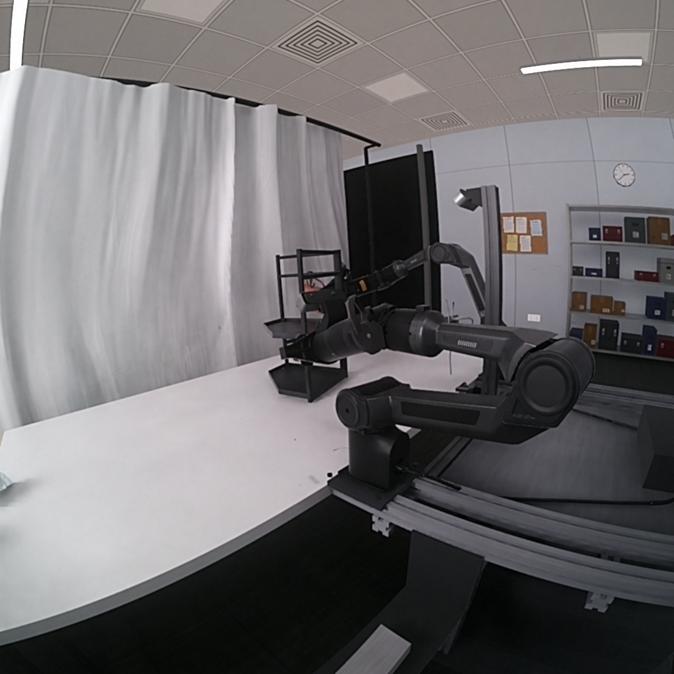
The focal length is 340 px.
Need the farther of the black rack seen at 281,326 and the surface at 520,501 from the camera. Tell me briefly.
It's the black rack seen at 281,326.

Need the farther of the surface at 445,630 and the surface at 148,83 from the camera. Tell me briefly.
It's the surface at 148,83.

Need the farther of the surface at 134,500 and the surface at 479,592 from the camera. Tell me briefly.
It's the surface at 479,592.

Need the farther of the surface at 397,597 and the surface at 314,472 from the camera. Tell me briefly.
It's the surface at 314,472.

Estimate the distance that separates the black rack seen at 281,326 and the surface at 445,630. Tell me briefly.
approx 88.7 cm

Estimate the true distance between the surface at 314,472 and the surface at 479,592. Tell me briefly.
Roughly 44.5 cm in a straight line.

